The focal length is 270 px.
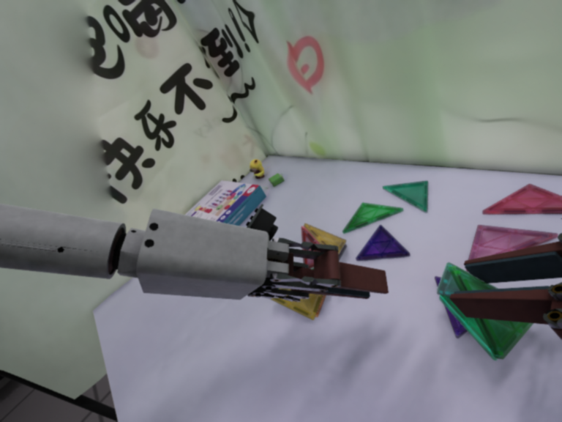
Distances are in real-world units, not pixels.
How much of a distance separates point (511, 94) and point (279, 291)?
14.70 inches

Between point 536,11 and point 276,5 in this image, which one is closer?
point 536,11

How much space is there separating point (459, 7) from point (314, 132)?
1.104 ft

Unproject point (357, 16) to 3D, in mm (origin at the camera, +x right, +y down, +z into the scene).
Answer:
(113, -286, 400)

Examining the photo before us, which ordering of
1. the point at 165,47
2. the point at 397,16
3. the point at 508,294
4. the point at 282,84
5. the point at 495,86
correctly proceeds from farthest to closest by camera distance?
the point at 165,47
the point at 282,84
the point at 397,16
the point at 495,86
the point at 508,294

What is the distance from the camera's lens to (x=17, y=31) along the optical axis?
456mm

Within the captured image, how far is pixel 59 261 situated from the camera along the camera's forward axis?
0.558ft

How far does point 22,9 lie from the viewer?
1.494 feet

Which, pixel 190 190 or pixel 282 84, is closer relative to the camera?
pixel 282 84

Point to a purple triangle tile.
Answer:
[380, 250]

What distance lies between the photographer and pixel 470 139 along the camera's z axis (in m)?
0.410

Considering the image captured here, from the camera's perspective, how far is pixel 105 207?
23.14 inches

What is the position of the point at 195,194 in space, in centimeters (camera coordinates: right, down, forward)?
(-22.6, -4.3, 71.2)

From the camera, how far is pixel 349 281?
23.2 cm

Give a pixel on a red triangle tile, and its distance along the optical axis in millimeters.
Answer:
(539, 204), 331 millimeters

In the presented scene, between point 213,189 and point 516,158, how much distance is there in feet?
2.038

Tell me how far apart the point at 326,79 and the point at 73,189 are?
0.552 meters

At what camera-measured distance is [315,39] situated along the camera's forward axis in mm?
493

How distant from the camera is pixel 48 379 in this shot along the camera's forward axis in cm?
59.0
